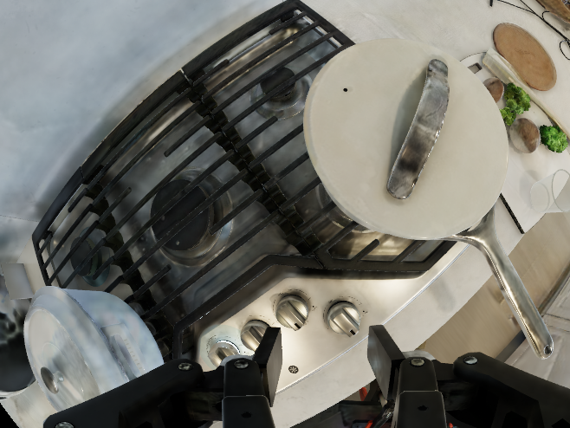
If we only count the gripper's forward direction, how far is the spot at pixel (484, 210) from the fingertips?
Along where the gripper points, the separation between its tips and the spot at pixel (484, 210) is 75 millimetres.

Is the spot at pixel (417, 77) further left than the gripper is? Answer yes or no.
No

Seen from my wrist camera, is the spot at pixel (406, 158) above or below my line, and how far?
In the wrist view, the vertical jog that puts the tool tip in line with the spot at pixel (406, 158) is 108 millimetres up.

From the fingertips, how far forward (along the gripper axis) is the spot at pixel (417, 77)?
The forward distance from the fingertips along the approach axis to the spot at pixel (417, 77) is 90 millimetres.

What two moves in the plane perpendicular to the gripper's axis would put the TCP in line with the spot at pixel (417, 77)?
In the gripper frame, pointing the fingers straight at the spot at pixel (417, 77) calls for a shift of 91 millimetres to the right and 193 millimetres up.

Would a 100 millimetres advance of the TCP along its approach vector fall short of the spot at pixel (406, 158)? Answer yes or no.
No

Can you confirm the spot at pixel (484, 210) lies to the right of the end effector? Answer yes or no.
Yes

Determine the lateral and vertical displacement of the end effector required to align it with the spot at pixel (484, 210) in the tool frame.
The alignment correction needed for the spot at pixel (484, 210) in the gripper's own frame is 141 millimetres to the right and 65 millimetres up.

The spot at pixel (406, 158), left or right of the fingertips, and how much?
The lateral shift required before the jaws line up with the spot at pixel (406, 158) is 65 millimetres to the right.

